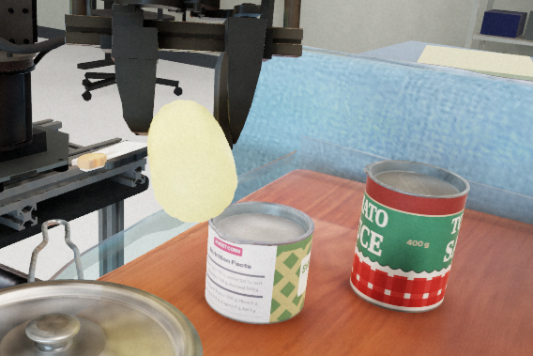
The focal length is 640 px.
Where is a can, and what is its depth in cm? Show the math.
Location: (277, 258)
Edge pixels: (207, 260), (308, 265)
Size in the image = √((308 − 207)² + (265 − 260)²) = 101 px
Real size ≈ 6.2 cm
Distance from the camera = focal length × real size ÷ size in the image = 640 × 6.2 ÷ 101 = 39.3 cm
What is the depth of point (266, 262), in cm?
37.0
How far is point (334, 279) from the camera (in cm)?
44.8
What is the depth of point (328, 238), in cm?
51.2
